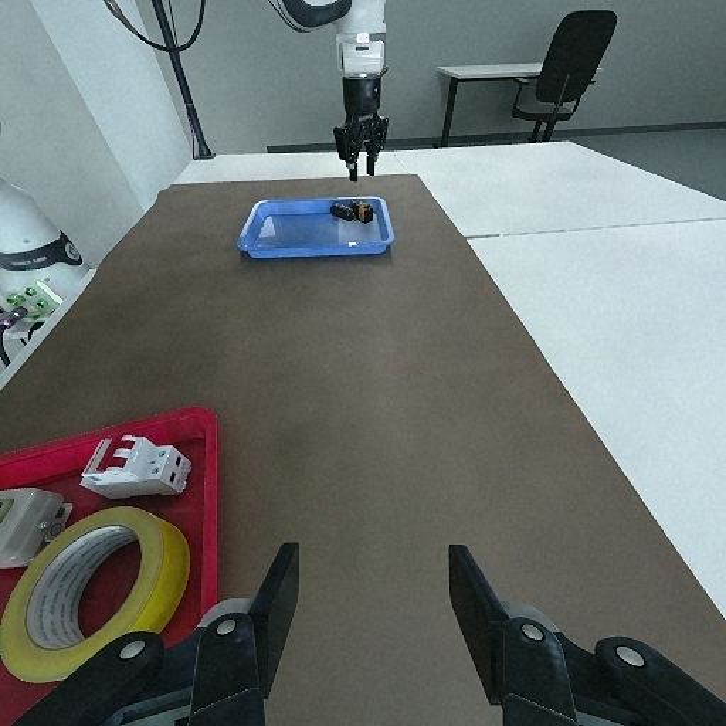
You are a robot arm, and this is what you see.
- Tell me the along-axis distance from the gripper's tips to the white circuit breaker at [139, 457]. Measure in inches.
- The white circuit breaker at [139, 457] is 7 in ahead.
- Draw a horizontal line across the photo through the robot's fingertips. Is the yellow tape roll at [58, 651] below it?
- Yes.
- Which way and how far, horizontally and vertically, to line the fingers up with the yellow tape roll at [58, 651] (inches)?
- Move 9 in left and 5 in down to align with the yellow tape roll at [58, 651].
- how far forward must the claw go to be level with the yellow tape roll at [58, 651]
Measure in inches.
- Still 4 in.
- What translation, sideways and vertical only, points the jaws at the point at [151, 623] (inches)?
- Go 7 in left and 5 in down.
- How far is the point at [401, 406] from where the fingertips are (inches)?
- 11 in, roughly.
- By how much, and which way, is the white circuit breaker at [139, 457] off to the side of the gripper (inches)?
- Something like 9 in left.
